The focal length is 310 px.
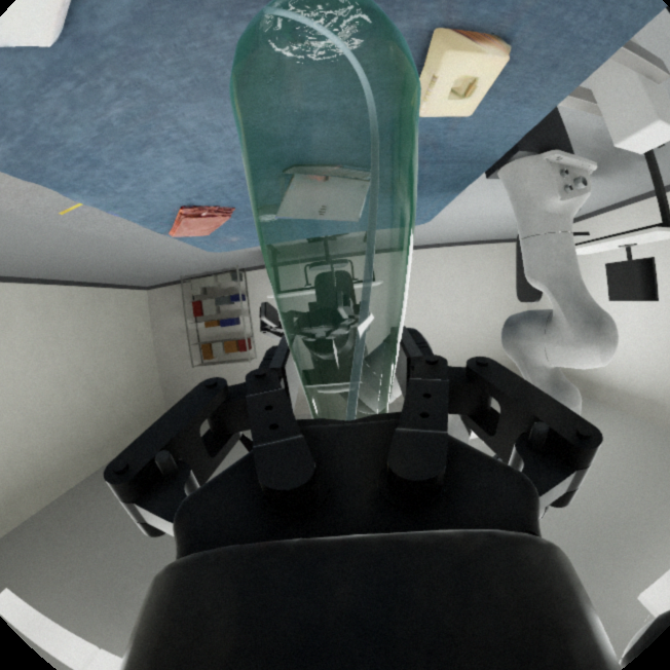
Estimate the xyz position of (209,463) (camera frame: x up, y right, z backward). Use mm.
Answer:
(-45, -43, -95)

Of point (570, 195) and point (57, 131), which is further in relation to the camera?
point (570, 195)

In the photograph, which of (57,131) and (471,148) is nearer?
(57,131)

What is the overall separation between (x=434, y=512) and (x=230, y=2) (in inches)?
11.18

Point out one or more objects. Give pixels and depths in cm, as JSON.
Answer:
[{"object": "reddish folded cloth", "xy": [208, 223], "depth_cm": 58.9}, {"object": "pale yellow block", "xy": [447, 91], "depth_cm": 21.7}, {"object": "green bottle", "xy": [337, 165], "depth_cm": 9.4}]

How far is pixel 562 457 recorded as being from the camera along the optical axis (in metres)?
0.06

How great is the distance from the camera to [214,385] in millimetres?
106

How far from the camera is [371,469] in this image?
0.07 metres

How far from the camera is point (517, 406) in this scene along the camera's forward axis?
0.262ft

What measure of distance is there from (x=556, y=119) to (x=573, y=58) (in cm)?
32.0

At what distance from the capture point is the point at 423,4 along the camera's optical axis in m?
0.13

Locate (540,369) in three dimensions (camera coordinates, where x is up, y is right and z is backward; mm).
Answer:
(-70, 383, -496)

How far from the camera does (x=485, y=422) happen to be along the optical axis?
0.10 metres

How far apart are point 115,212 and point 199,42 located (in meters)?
0.41

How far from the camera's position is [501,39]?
153mm

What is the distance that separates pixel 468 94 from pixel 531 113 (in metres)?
0.15

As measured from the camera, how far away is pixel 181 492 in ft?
0.23

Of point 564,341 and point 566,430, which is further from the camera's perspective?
point 564,341
